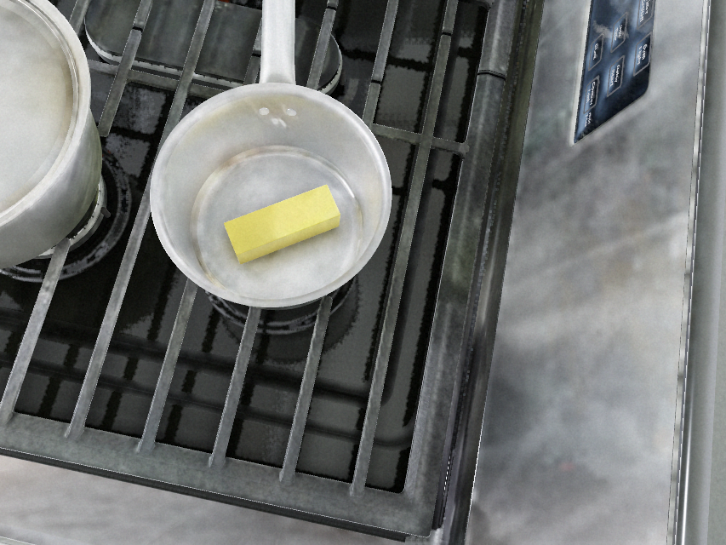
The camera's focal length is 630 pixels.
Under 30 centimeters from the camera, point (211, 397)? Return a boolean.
false
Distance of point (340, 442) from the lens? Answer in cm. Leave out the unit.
48.5
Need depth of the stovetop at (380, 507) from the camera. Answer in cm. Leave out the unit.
44.2
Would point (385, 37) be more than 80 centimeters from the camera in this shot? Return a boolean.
false
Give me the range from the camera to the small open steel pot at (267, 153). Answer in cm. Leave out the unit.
49.2
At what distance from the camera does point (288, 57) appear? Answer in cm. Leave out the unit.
43.3
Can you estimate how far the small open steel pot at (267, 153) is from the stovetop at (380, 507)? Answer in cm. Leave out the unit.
27.7
